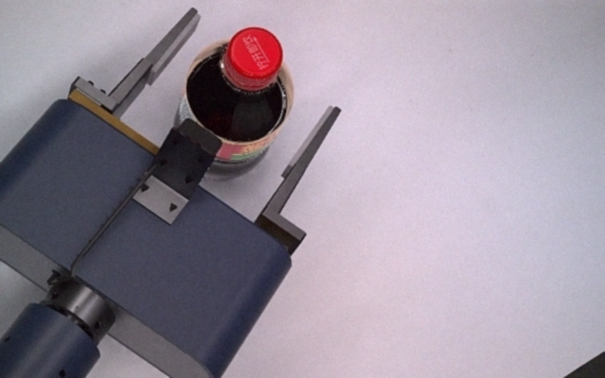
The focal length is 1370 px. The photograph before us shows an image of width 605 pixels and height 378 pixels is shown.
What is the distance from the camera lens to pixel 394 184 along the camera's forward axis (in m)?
0.89

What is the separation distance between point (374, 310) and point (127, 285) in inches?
8.47

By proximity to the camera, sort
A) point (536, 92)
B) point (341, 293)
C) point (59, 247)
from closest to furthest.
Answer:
point (59, 247) → point (341, 293) → point (536, 92)

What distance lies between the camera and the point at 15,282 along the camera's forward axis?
828 mm

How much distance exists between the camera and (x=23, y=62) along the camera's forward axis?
34.02 inches

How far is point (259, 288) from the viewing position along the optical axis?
72.3cm

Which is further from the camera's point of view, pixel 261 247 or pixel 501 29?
pixel 501 29

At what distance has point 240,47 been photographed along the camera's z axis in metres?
0.72

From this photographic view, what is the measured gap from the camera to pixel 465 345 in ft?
2.85

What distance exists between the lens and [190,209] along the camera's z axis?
727mm

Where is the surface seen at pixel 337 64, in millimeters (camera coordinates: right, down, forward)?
(23, -82, 903)

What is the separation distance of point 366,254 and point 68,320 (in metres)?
0.25

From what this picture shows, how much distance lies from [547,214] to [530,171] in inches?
1.20

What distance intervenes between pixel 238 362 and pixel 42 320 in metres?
0.19

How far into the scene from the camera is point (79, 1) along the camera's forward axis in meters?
0.88

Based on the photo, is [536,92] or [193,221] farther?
[536,92]

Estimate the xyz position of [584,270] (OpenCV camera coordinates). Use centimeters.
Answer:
(18.5, 5.3, 89.7)
